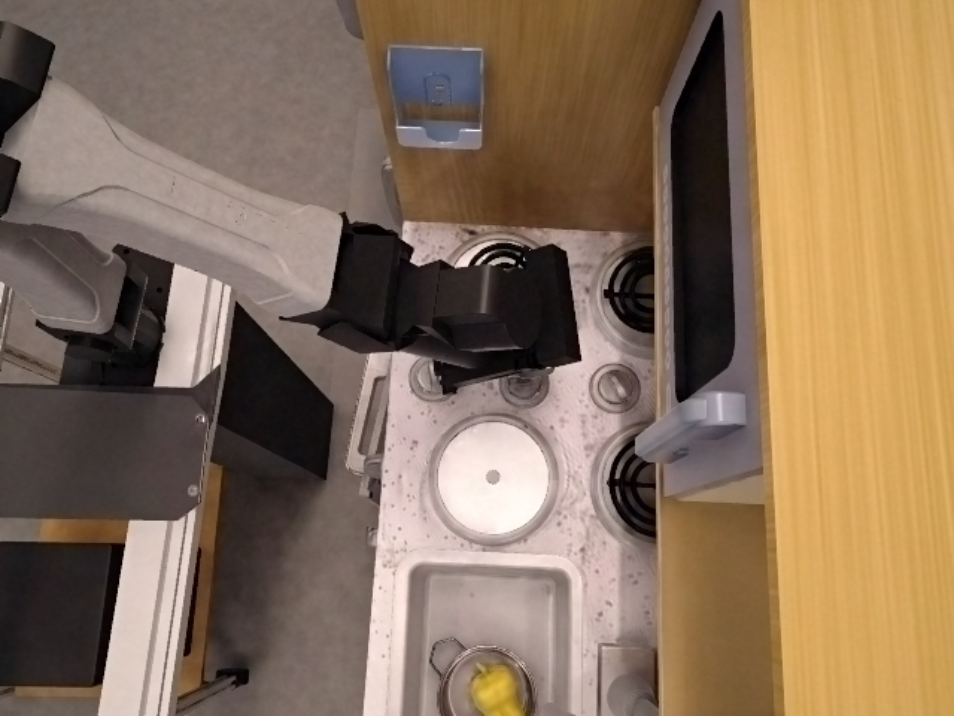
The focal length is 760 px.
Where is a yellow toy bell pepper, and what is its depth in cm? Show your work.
Location: (491, 689)
Endpoints: (471, 689), (515, 689)
Size in pixels = 515 - 471 = 44 px
Physical size ~ 4.4 cm
Distance from the camera = focal length * physical size / size in pixels = 760 * 4.4 / 44 = 76.0 cm
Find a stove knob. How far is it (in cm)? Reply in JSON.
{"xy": [614, 393], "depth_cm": 78.7}
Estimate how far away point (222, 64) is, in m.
1.611
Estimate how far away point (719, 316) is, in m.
0.446
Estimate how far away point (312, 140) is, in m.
1.564
